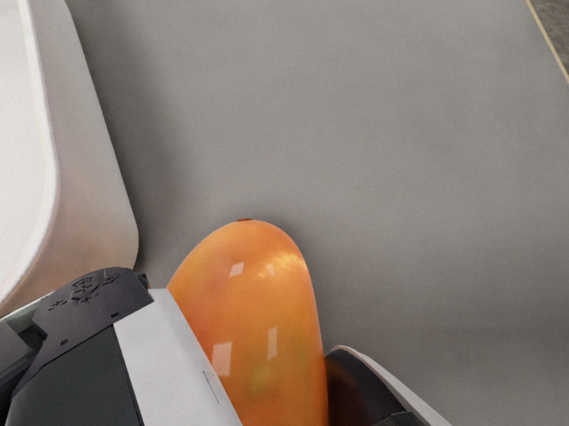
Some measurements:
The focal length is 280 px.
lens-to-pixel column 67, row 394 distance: 2.7 centimeters
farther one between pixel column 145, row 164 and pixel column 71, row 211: pixel column 145, row 164
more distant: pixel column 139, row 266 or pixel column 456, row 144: pixel column 456, row 144
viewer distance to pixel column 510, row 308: 17.2 centimeters
